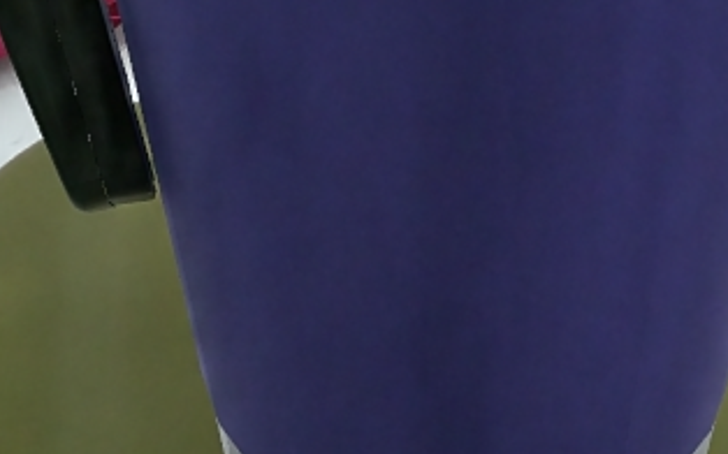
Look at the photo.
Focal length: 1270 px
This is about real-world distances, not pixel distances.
The vector from the spot at pixel [91, 330] to the spot at pixel [47, 195] has a length of 0.04 m.
The estimated depth of the spot at pixel [91, 330] from the camera is 0.23 m.
Checking the spot at pixel [522, 96] against the spot at pixel [47, 195], the one with less depth is the spot at pixel [522, 96].
The camera is separated from the spot at pixel [448, 283] by 0.08 m.
The distance between the camera and the spot at pixel [483, 38] comes out to 0.07 m.
From the viewpoint of this photo, the spot at pixel [337, 114] is 0.07 m away.
The spot at pixel [228, 218] has a depth from the camera of 0.09 m.
